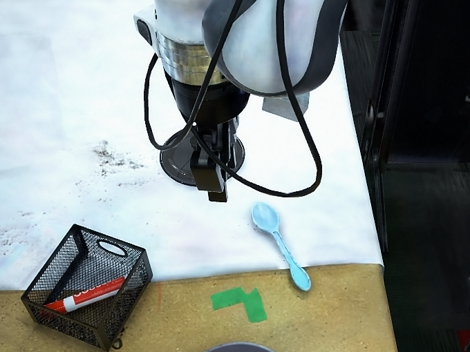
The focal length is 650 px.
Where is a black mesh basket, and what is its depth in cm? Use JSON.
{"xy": [78, 239], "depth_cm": 79.7}
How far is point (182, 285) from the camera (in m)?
0.796
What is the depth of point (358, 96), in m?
2.158
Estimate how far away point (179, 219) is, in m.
0.863
